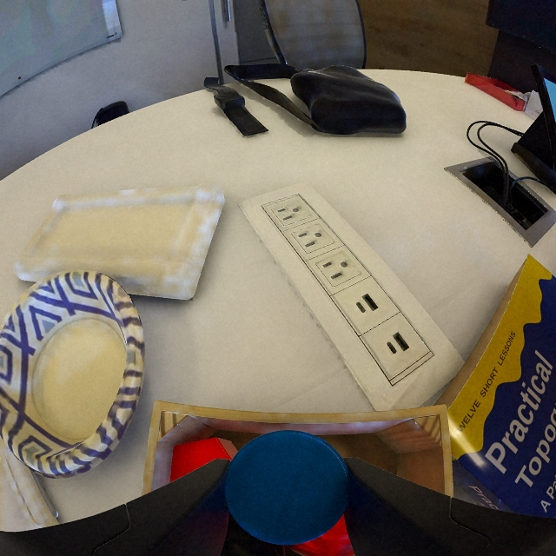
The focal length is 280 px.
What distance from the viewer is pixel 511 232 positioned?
10.07 inches

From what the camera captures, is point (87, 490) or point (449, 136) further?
point (449, 136)

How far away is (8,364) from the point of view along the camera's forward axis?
14.5 centimetres

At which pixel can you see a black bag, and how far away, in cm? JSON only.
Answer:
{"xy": [367, 110], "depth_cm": 34.1}

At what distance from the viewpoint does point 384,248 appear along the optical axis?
240 mm

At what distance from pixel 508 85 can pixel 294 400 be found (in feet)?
4.857

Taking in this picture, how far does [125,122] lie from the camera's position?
0.457 m

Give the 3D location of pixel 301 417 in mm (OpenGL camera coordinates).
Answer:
(10, -57, -107)

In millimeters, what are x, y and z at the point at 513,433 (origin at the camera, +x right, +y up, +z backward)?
(132, -87, -104)

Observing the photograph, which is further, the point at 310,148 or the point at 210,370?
the point at 310,148

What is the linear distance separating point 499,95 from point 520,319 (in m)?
1.045

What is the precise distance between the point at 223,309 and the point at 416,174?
28.5cm

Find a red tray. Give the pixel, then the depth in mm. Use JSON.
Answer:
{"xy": [477, 82], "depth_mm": 697}

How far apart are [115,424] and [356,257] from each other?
21.3 cm

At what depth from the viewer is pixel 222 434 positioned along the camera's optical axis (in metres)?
0.152

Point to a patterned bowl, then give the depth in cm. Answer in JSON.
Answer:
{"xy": [93, 350], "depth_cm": 18.4}

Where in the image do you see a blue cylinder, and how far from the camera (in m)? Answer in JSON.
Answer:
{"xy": [275, 496], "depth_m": 0.050}

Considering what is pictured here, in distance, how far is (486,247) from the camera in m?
0.242

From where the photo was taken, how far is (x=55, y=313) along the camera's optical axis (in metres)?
0.184

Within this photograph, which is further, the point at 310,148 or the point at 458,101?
the point at 458,101

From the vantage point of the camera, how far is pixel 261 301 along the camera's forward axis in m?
0.212
